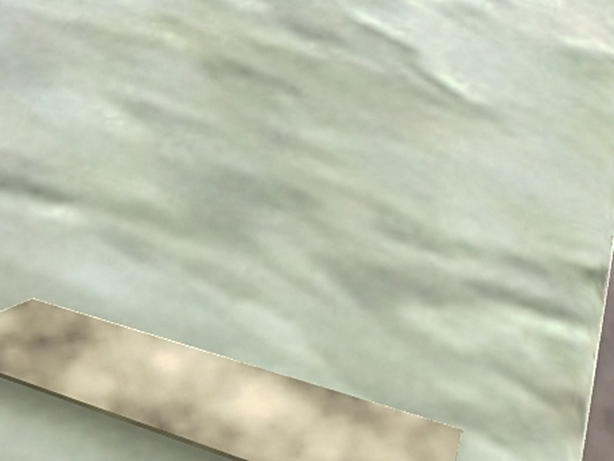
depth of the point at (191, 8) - 194 millimeters
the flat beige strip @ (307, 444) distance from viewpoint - 142 millimeters
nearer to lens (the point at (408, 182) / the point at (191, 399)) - the point at (191, 399)
